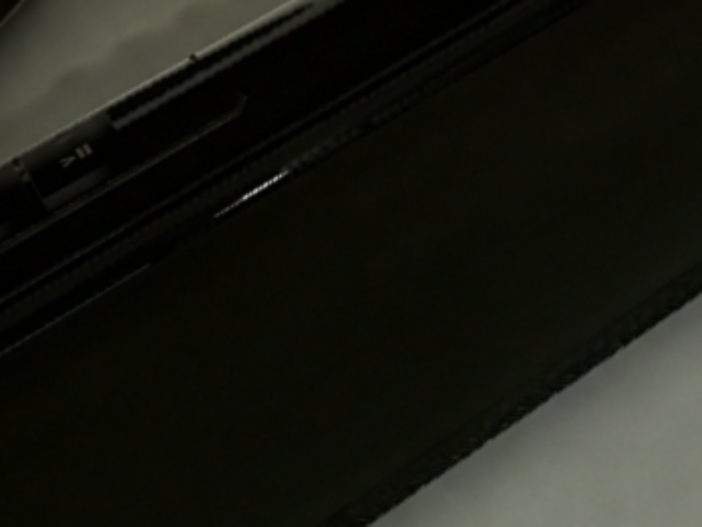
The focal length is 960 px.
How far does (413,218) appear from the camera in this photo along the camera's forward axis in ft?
0.40

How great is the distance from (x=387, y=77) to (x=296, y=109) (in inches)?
0.47

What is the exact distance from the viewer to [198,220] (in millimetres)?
116

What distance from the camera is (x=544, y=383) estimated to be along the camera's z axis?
0.472 feet

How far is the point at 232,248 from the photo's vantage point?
0.12 meters

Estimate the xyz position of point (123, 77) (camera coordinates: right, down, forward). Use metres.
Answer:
(-0.051, -0.041, 0.222)

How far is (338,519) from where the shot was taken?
5.38 inches

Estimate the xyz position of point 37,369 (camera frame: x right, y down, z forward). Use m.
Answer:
(-0.036, 0.012, 0.113)

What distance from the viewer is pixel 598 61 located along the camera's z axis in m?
0.13

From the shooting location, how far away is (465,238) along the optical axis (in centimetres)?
12.5

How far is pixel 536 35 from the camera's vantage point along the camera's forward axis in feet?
0.41

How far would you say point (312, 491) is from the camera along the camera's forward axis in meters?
0.13

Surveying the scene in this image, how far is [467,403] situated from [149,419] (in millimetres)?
46

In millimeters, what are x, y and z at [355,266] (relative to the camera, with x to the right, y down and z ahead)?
(1, 0, 121)
